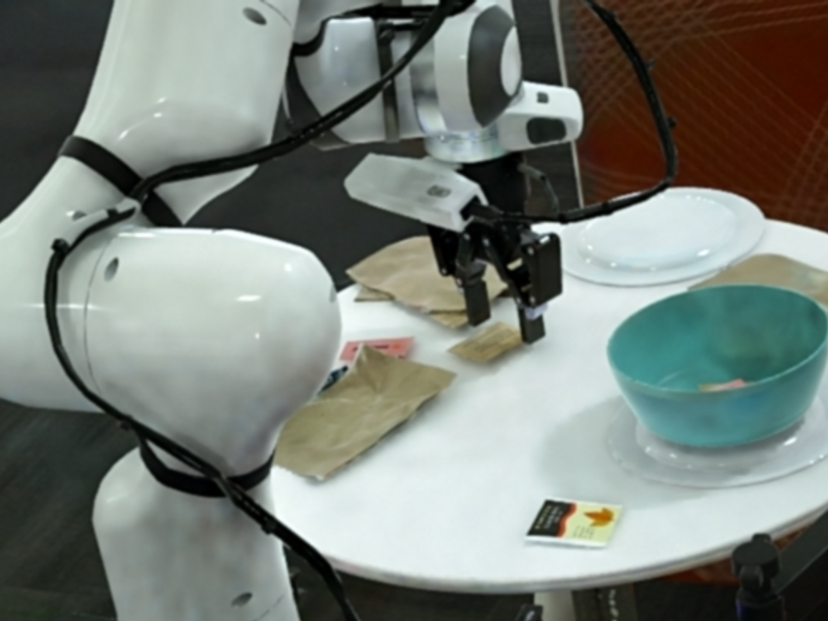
- width of the teal bowl seen at [714, 323]: 0.17 meters
- range to the teal bowl seen at [714, 323]: 2.07 meters
- depth reading for the brown sugar packet seen at [484, 347]: 2.21 meters
